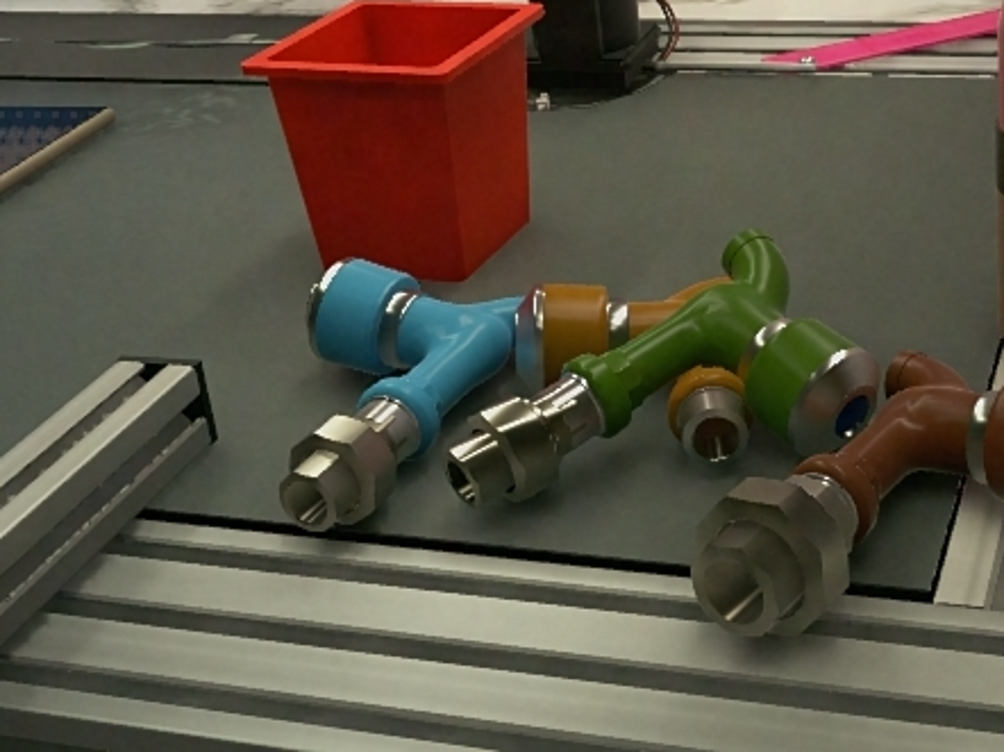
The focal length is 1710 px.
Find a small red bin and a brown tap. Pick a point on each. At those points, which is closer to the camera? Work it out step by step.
Small red bin: pixel (425, 164), depth ≈ 66.0 cm
Brown tap: pixel (796, 553), depth ≈ 44.8 cm
Depths: 44.8 < 66.0
Closer: brown tap
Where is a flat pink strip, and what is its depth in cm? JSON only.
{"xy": [959, 30], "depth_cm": 92.8}
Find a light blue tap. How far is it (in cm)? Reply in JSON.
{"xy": [403, 416], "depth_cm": 54.3}
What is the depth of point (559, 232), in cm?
72.2
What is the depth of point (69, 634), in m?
0.490
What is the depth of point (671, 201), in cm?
74.4
